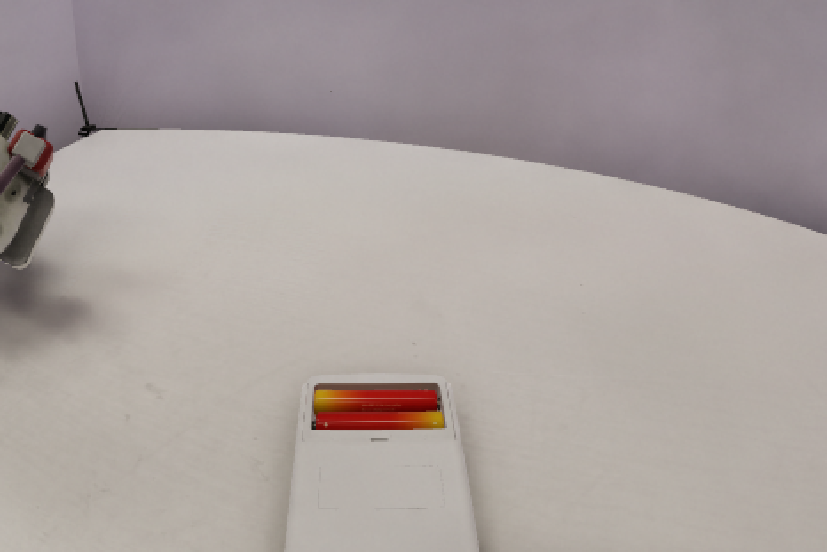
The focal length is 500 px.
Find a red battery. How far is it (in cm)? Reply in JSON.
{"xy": [382, 396], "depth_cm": 17.1}
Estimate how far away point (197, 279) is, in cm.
26.7
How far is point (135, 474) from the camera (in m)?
0.161
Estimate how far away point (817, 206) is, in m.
0.359
